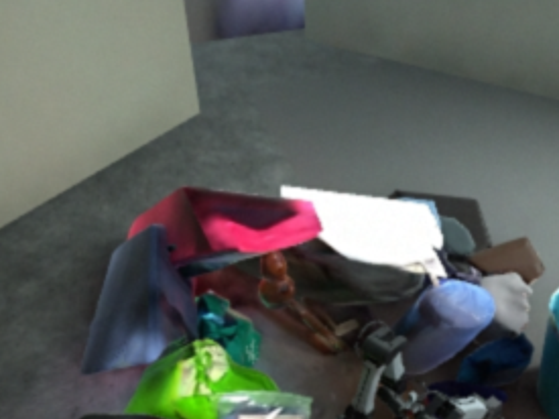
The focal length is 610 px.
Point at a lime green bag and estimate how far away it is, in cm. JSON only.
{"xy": [175, 393], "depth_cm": 187.2}
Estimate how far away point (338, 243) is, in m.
2.225
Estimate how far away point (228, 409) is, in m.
1.883
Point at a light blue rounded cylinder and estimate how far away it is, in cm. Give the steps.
Location: (444, 336)
Endpoints: (425, 288), (457, 351)
Apparent span = √((457 - 425)² + (351 - 288)²) = 71 px
Real span ≈ 25.9 cm
Depth = focal length · real span / apparent span = 610 · 25.9 / 71 = 222.5 cm
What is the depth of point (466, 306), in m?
2.135
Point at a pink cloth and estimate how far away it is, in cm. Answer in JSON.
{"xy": [210, 224], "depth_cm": 221.2}
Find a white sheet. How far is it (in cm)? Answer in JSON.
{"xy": [393, 247], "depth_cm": 220.1}
